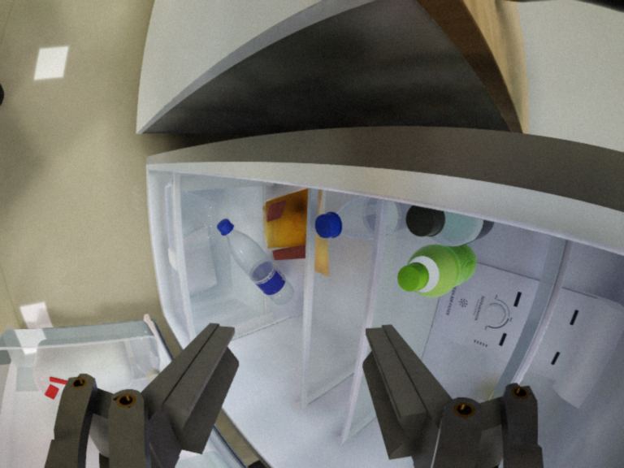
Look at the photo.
Prompt: Given the spot at pixel (196,75) and the clear water bottle at (240,250), return the one farther from the camera.
Response: That would be the clear water bottle at (240,250).

Prompt: When you look at this picture and think about how far things are from the camera, which would you say is nearer, the spot at pixel (413,403) or the spot at pixel (337,102)?
Response: It's the spot at pixel (413,403).

Prompt: Give me the depth of the spot at pixel (206,381).
Response: Looks like 3.0 inches.

Prompt: Find the depth of the spot at pixel (205,352).
Response: The spot at pixel (205,352) sits about 3.6 inches away.

